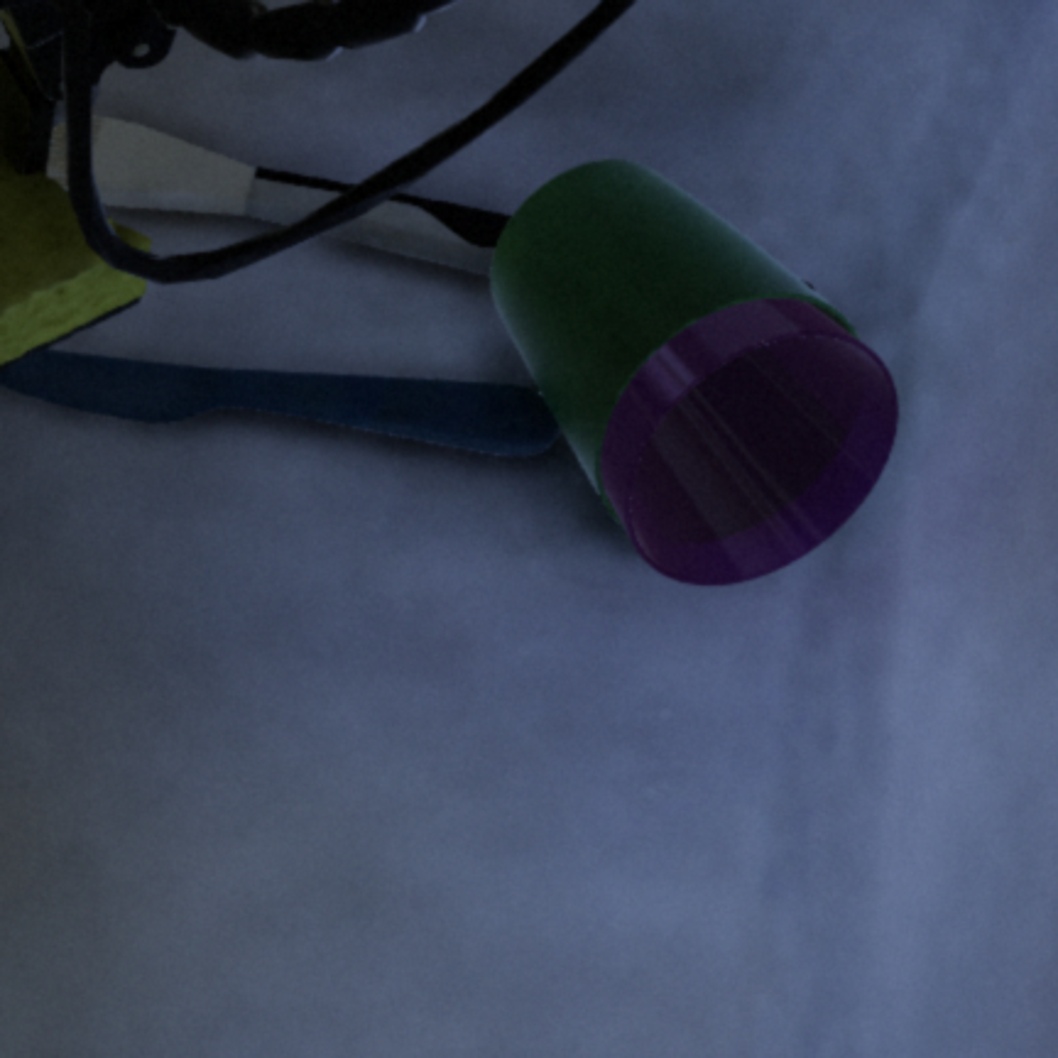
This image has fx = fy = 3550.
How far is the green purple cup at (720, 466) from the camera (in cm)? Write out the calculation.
True size ≈ 7.6 cm
Edge pixels: (636, 551), (851, 335)
Apparent size = √((851 − 636)² + (551 − 335)²) = 305 px
Distance from the camera = focal length × true size ÷ apparent size = 3550 × 7.6 ÷ 305 = 88.5 cm
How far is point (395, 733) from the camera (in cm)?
85.3
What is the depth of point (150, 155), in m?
0.981
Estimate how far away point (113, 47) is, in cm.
82.4
